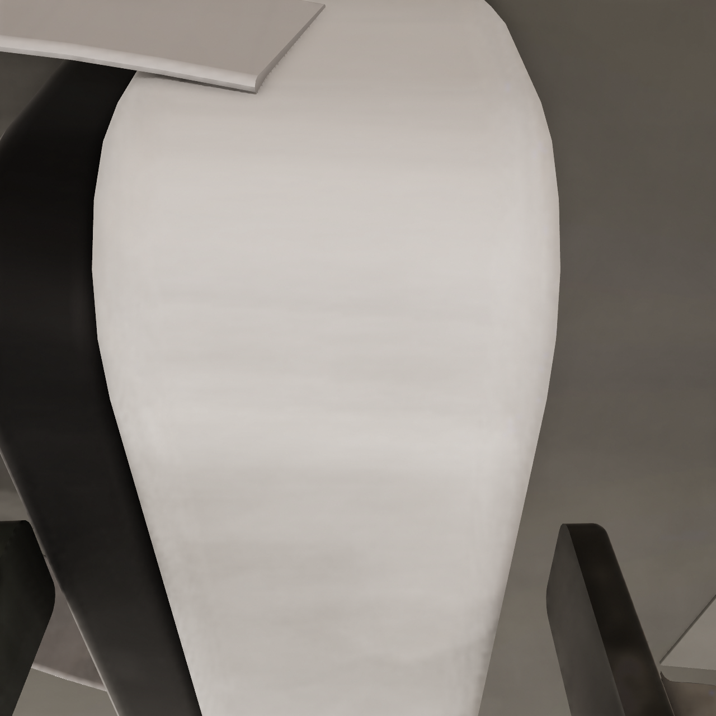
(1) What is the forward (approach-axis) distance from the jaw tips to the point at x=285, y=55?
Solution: 7 mm.
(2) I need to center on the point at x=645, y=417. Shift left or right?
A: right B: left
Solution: A
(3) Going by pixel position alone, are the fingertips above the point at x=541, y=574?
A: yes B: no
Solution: A
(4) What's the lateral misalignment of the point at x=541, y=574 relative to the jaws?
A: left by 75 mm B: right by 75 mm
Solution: B
